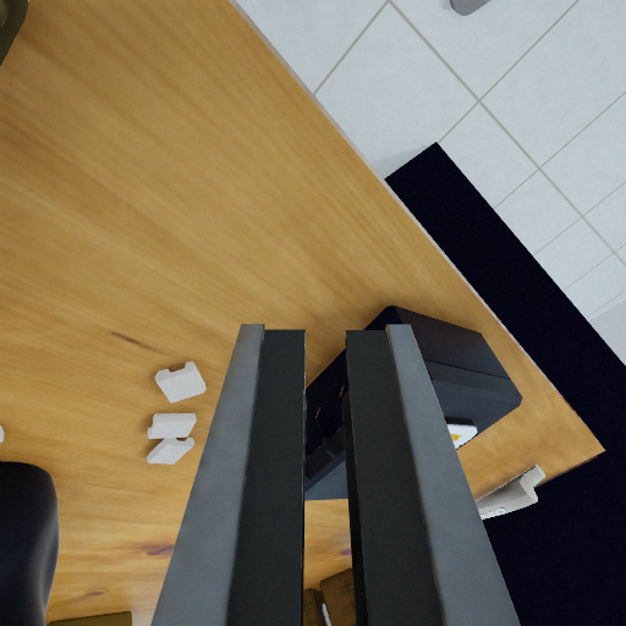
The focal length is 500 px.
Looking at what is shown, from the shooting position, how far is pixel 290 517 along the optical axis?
6.2cm

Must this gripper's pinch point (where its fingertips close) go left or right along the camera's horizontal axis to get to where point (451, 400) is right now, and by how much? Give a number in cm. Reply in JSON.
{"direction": "right", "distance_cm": 6.6}

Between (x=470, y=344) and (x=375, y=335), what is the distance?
0.695 ft

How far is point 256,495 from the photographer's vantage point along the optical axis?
0.064 m

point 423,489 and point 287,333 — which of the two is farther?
point 287,333

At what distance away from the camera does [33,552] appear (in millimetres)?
245

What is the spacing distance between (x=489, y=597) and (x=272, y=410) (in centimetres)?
3.7

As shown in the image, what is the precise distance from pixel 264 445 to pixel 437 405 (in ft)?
0.087

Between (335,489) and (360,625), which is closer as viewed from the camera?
(360,625)

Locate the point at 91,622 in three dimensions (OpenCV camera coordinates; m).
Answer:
(-0.229, 0.320, 0.516)

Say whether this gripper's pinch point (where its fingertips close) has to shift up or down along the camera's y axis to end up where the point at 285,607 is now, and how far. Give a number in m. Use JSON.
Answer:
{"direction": "down", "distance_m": 0.019}

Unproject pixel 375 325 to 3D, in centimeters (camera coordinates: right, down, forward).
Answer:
(3.3, 0.7, 26.1)

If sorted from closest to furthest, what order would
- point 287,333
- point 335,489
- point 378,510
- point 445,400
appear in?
1. point 378,510
2. point 287,333
3. point 445,400
4. point 335,489

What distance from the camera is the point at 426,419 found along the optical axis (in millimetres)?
73

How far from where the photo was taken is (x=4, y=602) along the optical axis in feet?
0.725

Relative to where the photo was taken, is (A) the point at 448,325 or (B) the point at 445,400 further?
(A) the point at 448,325

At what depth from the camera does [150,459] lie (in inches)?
11.73

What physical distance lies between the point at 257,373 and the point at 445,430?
31 mm

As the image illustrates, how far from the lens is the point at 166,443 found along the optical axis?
290 millimetres

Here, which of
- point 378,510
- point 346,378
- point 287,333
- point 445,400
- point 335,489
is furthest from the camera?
point 335,489

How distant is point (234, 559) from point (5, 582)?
0.232 metres

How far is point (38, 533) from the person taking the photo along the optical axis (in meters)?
0.250

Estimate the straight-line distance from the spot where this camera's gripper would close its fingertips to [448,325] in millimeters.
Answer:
203

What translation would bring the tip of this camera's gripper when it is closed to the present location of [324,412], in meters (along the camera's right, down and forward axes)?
(0.004, 0.043, 0.182)

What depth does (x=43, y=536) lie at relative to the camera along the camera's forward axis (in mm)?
256

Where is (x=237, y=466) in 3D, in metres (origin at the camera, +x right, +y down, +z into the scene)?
(-0.010, 0.020, 0.067)

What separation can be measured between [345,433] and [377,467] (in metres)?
0.027
